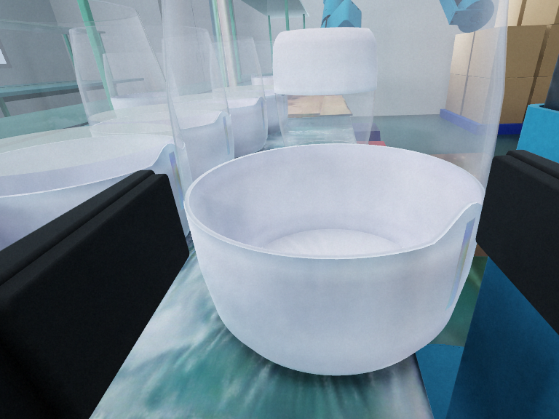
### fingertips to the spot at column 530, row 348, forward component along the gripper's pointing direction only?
12.4 centimeters

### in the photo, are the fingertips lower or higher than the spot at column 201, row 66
lower

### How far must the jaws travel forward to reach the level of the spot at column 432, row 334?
3.9 centimeters

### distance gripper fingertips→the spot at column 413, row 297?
7.0 centimeters

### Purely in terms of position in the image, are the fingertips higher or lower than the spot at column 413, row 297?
higher

